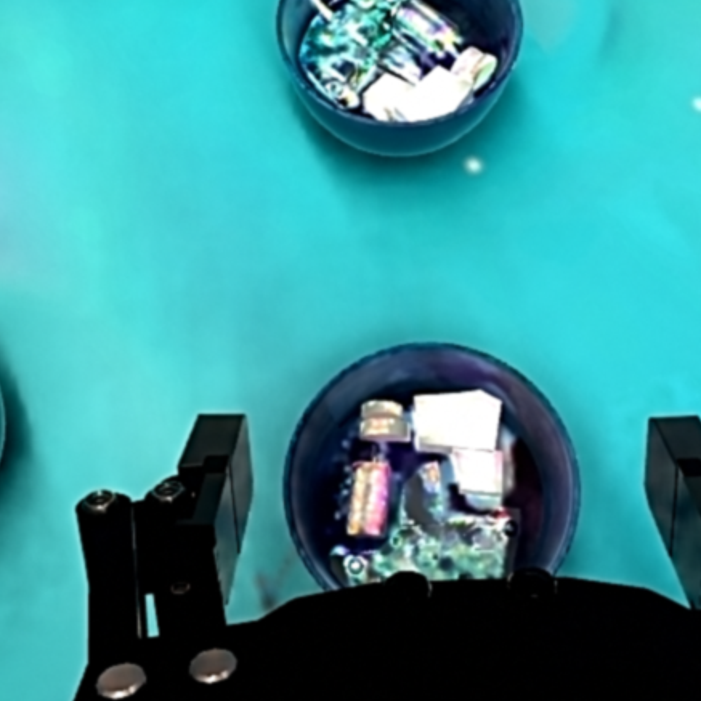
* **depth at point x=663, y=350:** 26 centimetres.
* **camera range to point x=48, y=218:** 28 centimetres.
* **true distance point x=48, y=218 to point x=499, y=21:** 13 centimetres.
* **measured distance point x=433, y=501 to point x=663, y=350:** 7 centimetres.
